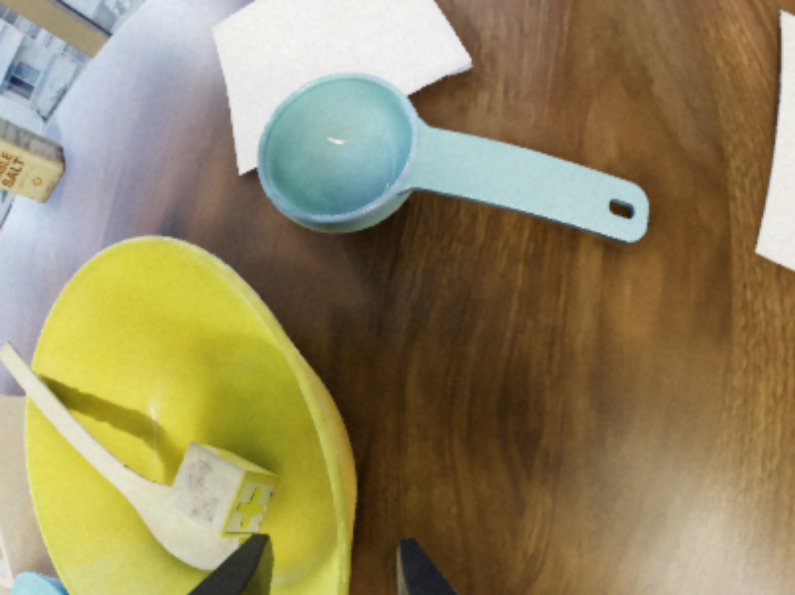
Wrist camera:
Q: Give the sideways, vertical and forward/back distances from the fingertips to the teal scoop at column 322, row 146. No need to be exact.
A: Left 0 inches, up 4 inches, forward 4 inches
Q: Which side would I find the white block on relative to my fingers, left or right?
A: Left
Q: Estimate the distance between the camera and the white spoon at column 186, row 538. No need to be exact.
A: About 7 inches
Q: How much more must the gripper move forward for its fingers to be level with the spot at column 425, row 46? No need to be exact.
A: About 4 inches
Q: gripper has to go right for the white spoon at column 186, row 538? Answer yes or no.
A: No
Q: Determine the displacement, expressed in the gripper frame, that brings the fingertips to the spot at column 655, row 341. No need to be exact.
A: Right 4 inches, up 2 inches, forward 2 inches
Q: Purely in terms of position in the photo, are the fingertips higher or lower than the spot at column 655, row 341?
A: Lower
